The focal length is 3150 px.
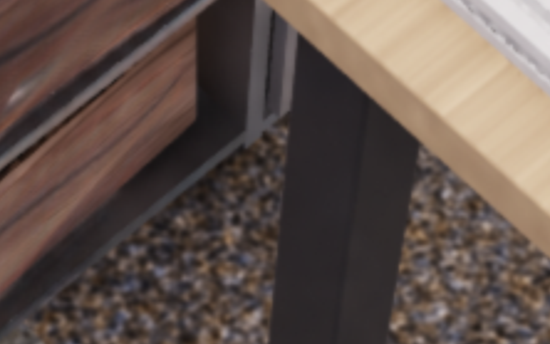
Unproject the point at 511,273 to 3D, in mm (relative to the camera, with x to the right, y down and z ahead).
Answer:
(117, 50, 1560)

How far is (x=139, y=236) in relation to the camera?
5.119ft

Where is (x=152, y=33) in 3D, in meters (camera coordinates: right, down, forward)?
(-0.055, -0.062, 1.402)

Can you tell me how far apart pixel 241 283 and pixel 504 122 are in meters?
0.574

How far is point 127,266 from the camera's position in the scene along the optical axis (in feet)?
5.092

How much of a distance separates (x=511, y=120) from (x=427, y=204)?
1.934ft

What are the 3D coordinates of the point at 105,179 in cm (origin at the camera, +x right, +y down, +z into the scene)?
(-8.2, 0.4, 152.4)

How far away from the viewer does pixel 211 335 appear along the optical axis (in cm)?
153.6

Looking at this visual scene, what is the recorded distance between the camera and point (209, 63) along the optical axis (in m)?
1.553

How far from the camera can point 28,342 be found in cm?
152.9

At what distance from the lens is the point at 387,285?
1220 mm

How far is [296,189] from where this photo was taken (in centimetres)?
115.3

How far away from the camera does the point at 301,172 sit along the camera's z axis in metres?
1.139

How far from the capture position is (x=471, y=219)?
5.162ft
